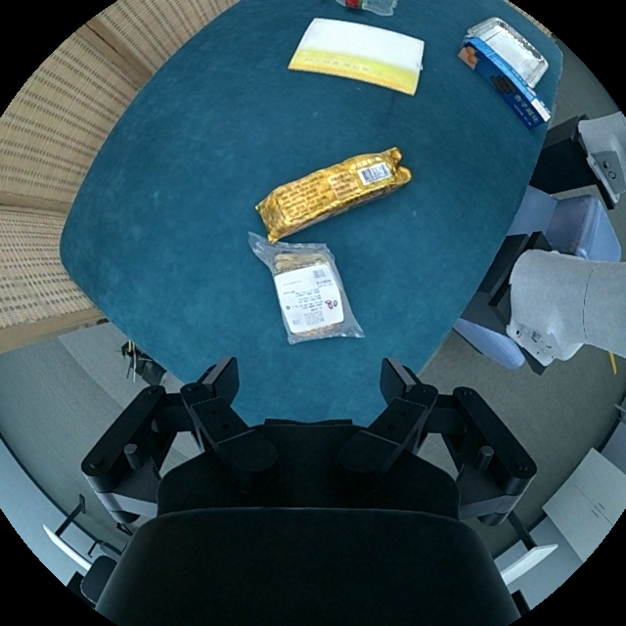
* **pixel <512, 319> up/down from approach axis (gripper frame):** down 1.0 cm
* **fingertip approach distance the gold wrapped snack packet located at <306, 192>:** 14.6 cm
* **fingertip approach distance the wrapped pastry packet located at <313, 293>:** 13.5 cm
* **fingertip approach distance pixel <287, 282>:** 14.0 cm
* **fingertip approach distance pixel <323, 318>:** 13.8 cm
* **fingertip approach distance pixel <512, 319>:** 16.1 cm
